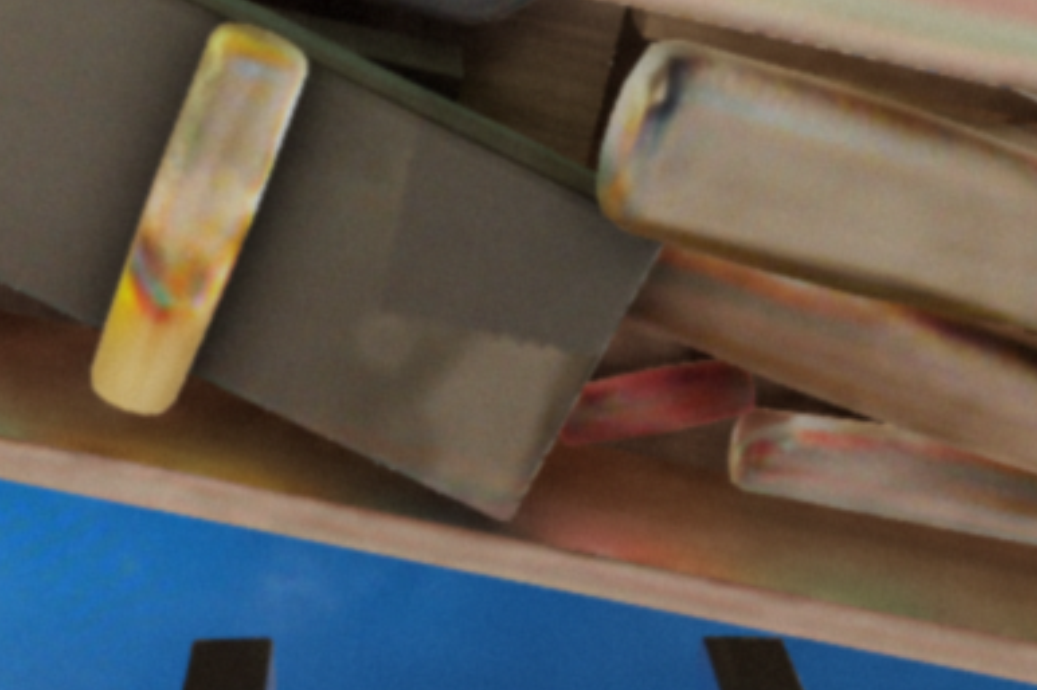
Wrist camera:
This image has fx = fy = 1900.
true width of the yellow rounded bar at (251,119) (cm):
1.8
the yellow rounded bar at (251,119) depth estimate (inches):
12.5
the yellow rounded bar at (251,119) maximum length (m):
0.072
